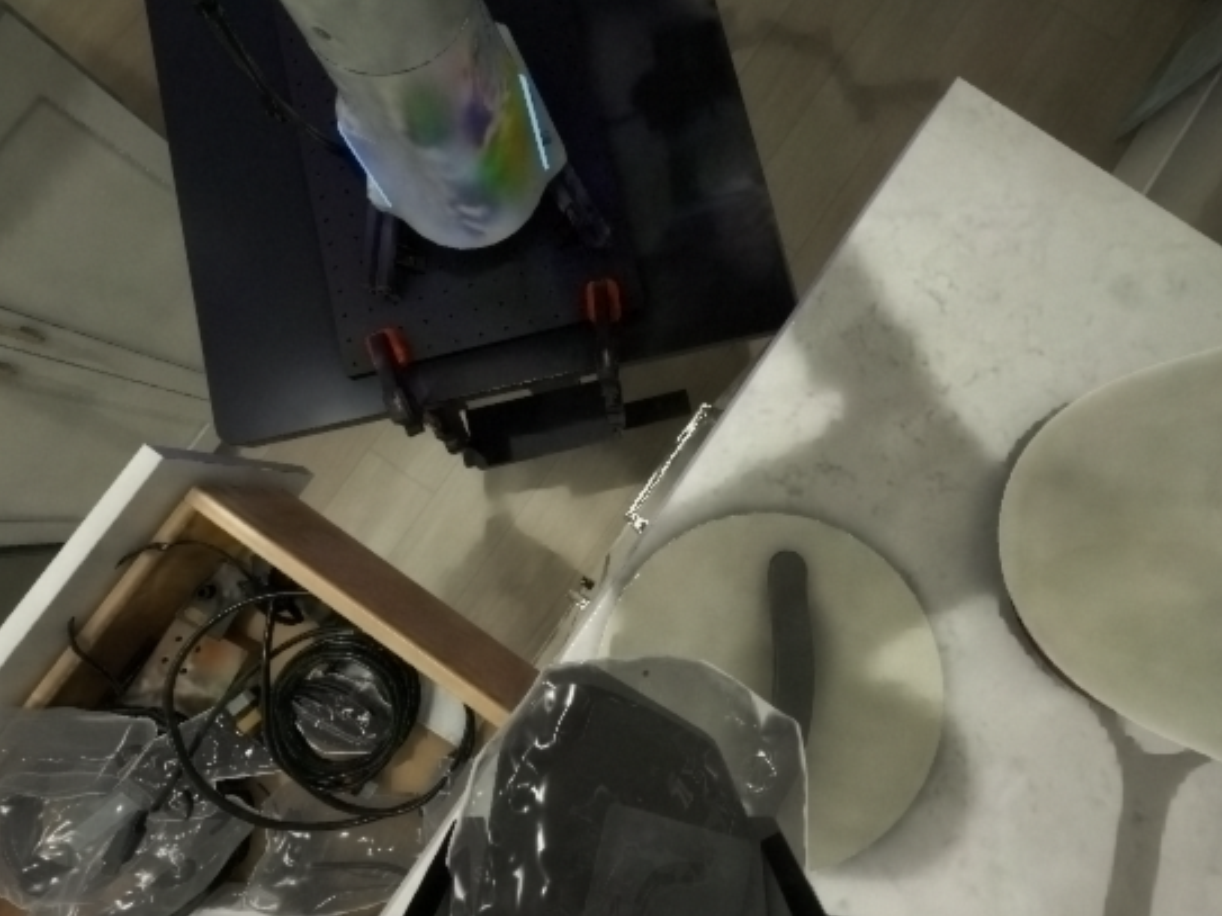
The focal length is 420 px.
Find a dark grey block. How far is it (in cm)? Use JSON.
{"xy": [678, 788], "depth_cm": 9.9}
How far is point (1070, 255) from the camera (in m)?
0.266
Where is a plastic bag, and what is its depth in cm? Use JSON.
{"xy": [7, 761], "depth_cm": 32.4}
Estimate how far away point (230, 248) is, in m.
0.430
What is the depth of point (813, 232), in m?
1.261
